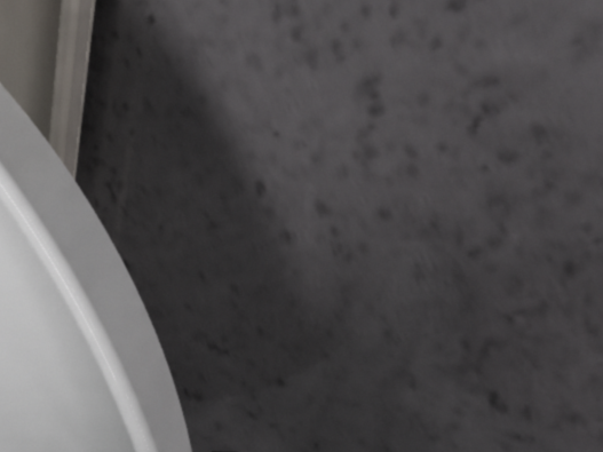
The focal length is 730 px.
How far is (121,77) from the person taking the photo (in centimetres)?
14.6

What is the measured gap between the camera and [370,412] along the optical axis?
0.519 ft

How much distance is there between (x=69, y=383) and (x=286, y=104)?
2.64 inches

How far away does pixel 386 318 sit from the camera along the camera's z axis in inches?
5.87

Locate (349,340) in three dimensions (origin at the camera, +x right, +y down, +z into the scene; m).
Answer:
(0.009, 0.023, 0.153)

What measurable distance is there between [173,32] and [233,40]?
13 millimetres

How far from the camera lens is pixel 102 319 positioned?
7.0 centimetres

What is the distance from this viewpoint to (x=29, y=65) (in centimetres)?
14.9

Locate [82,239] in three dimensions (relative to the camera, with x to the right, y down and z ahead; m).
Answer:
(-0.023, 0.001, 0.074)

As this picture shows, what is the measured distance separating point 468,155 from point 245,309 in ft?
0.19

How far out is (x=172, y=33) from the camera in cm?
14.0

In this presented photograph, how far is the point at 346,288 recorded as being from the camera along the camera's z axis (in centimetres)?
14.9

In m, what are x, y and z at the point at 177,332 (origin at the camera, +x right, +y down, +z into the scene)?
(-0.028, 0.024, 0.166)

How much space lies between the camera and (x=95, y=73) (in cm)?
14.8

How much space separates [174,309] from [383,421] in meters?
0.05

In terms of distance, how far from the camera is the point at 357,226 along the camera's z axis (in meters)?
0.14
